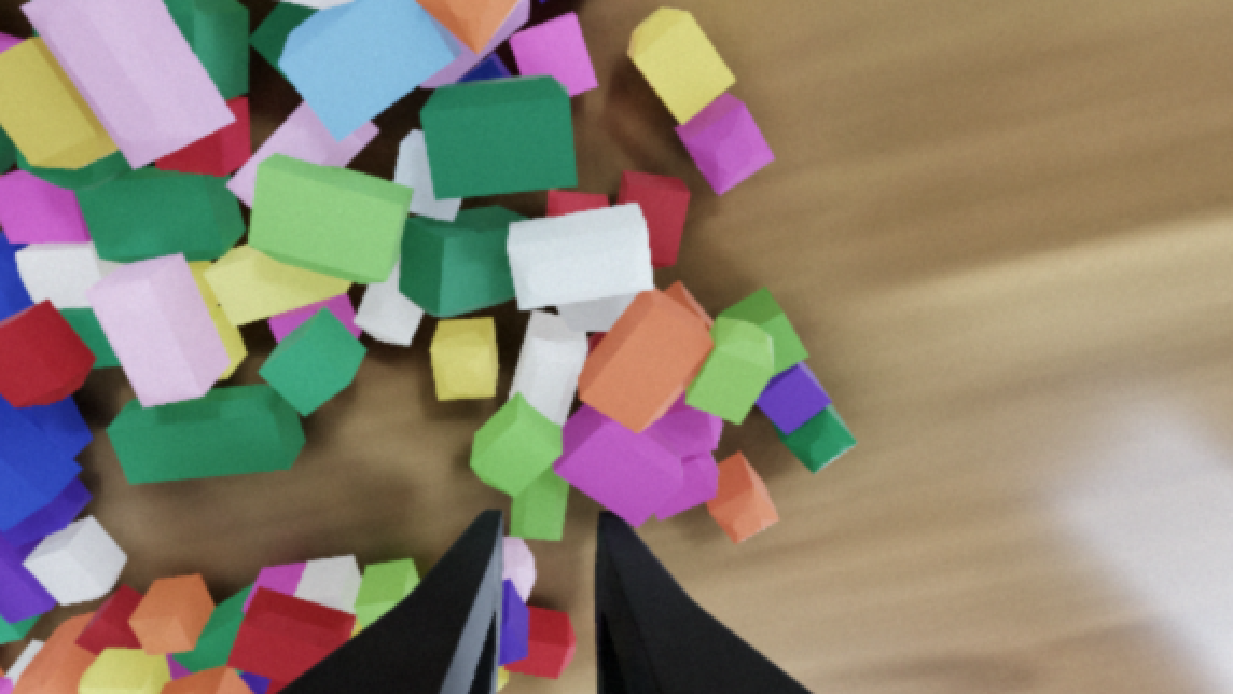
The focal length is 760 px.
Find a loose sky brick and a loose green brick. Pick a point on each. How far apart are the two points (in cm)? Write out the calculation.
Loose sky brick: pixel (380, 37), depth ≈ 8.0 cm
Loose green brick: pixel (496, 149), depth ≈ 8.4 cm
Gap across the image ≈ 1.6 cm
Depth gap = 8.4 - 8.0 = 0.4 cm
Total distance = √(gap across the image² + depth gap²) = √(1.6² + 0.4²) = 1.6 cm
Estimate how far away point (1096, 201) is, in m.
0.107
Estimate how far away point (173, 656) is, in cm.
13.0
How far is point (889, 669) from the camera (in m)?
0.148
